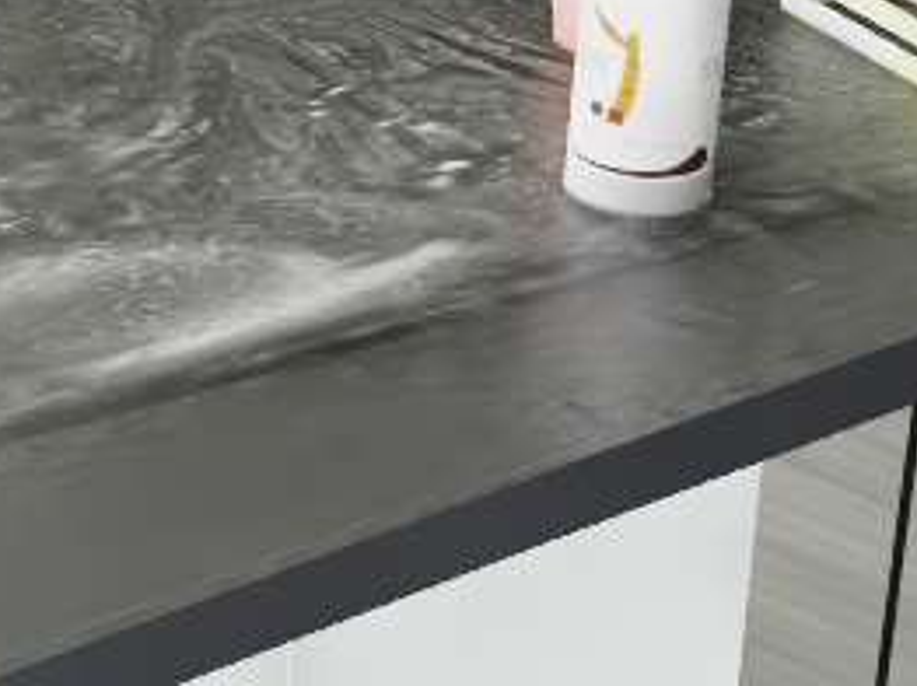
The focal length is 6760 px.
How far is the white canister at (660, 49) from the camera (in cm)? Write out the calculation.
True size ≈ 7.6 cm
Edges: (577, 42), (724, 56)
Size in pixels = √((724 - 577)² + (56 - 42)²) = 148 px
Distance from the camera = focal length · true size / size in pixels = 6760 · 7.6 / 148 = 347.1 cm
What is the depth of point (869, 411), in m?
3.380
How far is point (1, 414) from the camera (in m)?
3.185
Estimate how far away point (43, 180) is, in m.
3.475
